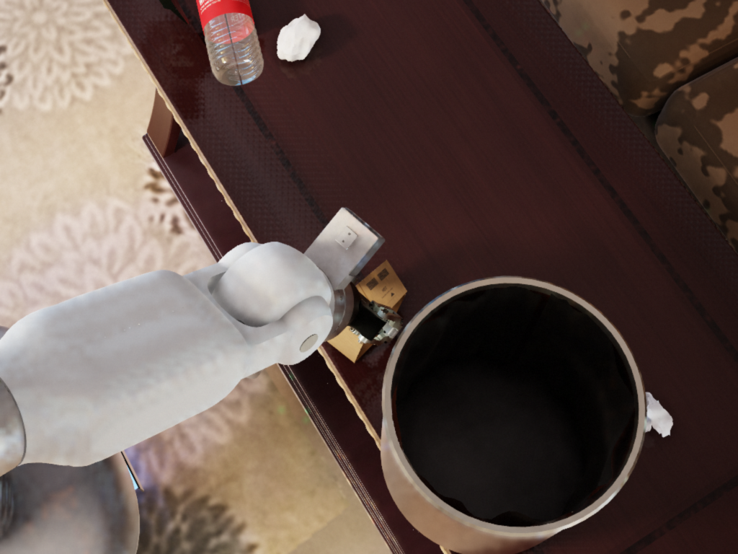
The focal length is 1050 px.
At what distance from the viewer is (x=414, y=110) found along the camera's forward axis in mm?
1253

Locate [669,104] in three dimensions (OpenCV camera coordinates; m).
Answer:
(0.502, -0.289, 1.750)

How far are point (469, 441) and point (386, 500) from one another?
0.749 metres

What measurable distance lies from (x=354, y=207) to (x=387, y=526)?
0.786 m

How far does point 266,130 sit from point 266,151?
0.028m

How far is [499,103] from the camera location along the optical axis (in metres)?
1.256

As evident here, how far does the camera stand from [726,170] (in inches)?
66.46

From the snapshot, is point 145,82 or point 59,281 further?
point 145,82

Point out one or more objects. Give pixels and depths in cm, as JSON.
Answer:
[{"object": "clear plastic bottle", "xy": [233, 27], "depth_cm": 121.8}, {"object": "crumpled white paper", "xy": [294, 42], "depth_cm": 123.9}]

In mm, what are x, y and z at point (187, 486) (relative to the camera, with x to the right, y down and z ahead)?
(-331, 382, 1910)

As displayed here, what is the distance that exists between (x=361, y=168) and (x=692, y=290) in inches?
15.85

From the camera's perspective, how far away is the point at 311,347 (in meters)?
0.834

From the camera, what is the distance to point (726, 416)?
1.130 metres

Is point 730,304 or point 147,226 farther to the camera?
point 147,226

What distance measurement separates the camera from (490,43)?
1284 mm

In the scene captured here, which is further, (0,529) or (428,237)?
(0,529)

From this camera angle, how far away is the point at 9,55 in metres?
2.210

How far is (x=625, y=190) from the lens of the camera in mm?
1219
